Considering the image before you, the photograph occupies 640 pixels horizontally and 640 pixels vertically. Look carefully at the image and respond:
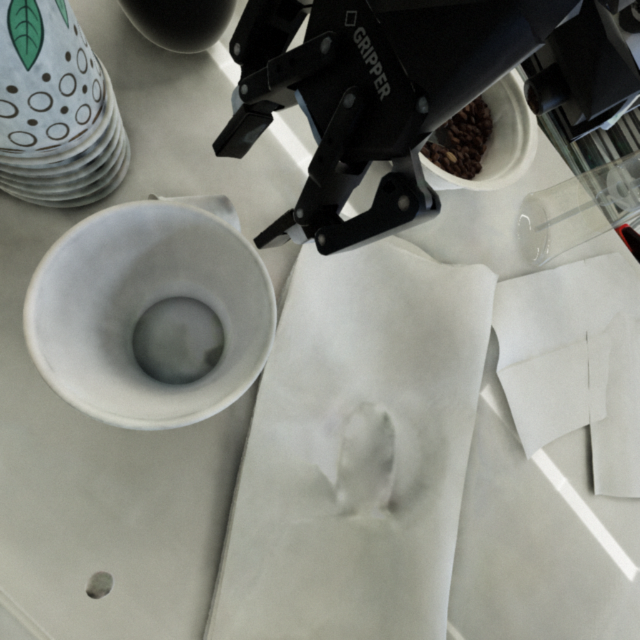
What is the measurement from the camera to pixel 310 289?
0.259 m

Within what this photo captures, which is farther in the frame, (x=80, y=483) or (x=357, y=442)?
(x=357, y=442)

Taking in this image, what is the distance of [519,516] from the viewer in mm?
309

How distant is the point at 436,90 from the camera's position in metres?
0.133

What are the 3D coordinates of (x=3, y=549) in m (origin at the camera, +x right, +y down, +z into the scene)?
(-0.175, 0.126, 0.198)

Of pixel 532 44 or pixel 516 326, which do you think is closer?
pixel 532 44

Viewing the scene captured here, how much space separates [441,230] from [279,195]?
15.4 centimetres

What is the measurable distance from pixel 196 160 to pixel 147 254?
0.127 metres

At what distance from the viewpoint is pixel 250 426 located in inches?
9.72

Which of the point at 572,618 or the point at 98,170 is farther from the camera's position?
the point at 572,618

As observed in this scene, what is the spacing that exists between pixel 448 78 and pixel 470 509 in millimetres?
305

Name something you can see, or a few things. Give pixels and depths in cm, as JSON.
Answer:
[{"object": "white paper sheet", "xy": [525, 325], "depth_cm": 33.6}]

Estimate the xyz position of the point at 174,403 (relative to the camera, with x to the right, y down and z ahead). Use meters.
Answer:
(-0.066, 0.038, 0.163)

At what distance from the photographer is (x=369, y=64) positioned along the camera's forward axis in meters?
0.150

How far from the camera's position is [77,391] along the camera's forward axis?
0.425ft

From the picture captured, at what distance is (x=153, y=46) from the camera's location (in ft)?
0.895

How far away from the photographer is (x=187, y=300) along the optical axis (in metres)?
0.243

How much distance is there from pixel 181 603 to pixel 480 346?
0.911 ft
